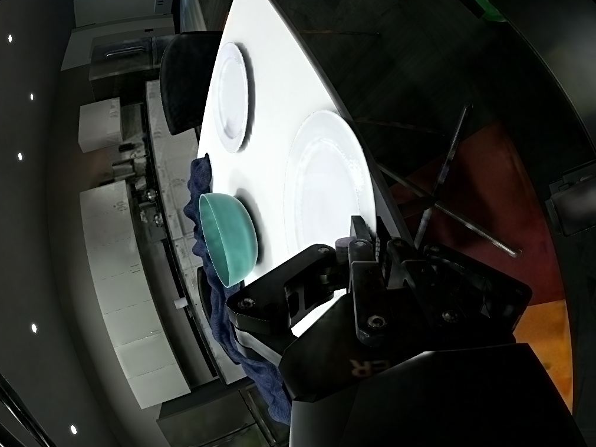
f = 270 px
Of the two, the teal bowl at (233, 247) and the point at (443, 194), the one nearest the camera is the teal bowl at (233, 247).
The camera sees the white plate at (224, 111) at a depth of 0.445m.
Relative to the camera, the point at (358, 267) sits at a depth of 0.102m.
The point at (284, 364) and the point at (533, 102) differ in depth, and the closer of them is the point at (284, 364).
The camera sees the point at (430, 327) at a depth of 0.075m.
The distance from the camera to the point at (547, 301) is 0.555m.
